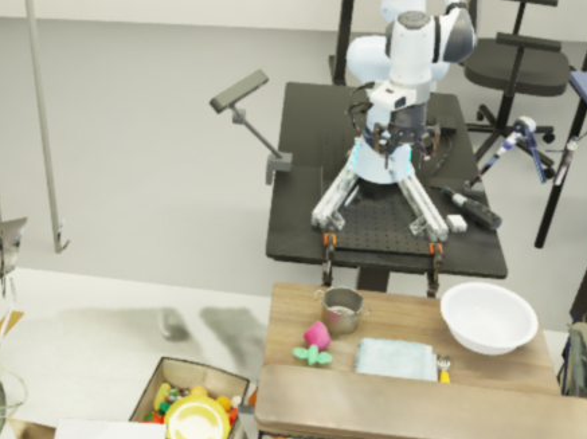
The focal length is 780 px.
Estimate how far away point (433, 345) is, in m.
1.74
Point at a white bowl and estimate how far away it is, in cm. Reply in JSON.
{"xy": [512, 321], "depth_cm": 177.4}
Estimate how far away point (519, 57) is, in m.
3.27
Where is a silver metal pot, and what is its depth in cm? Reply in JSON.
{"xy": [343, 316], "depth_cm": 171.9}
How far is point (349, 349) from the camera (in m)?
1.72
